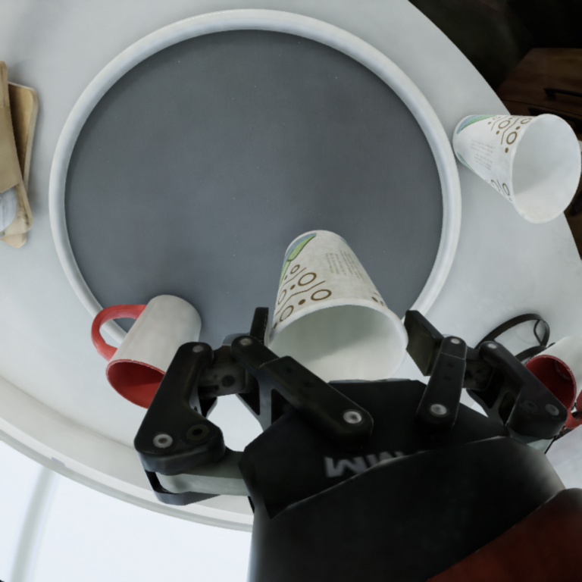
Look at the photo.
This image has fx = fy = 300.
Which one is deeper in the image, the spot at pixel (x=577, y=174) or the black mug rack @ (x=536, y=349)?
The black mug rack @ (x=536, y=349).
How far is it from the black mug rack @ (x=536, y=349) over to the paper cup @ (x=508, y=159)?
36.0 cm.
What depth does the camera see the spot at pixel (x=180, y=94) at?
20.1 cm.
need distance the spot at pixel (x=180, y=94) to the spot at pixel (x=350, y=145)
15.4 cm.
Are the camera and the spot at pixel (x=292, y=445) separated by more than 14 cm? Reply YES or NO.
NO.
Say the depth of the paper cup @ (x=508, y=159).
15.5 cm.
